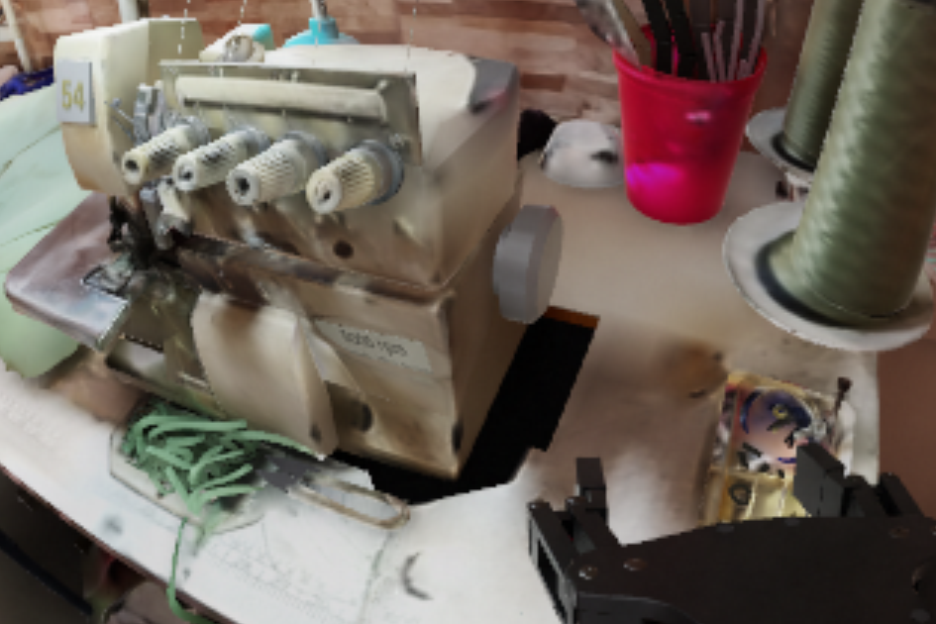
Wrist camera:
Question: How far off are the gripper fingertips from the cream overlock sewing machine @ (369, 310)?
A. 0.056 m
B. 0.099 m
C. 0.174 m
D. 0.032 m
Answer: C

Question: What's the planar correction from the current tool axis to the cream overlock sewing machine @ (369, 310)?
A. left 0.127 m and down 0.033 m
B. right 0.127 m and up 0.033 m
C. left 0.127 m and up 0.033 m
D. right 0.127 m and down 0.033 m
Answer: C

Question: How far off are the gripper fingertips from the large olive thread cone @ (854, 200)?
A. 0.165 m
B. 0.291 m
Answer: A

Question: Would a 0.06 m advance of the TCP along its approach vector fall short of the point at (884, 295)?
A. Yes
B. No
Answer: A

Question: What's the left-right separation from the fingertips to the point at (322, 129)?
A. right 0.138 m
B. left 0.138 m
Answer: B

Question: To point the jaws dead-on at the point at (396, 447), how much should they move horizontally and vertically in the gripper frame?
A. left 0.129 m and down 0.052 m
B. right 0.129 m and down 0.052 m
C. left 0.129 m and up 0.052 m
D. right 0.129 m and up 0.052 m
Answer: A

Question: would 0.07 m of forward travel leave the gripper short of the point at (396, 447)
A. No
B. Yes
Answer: B

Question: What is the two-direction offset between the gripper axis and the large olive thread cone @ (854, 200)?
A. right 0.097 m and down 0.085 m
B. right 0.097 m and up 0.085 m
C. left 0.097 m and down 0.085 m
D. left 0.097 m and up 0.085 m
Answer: B

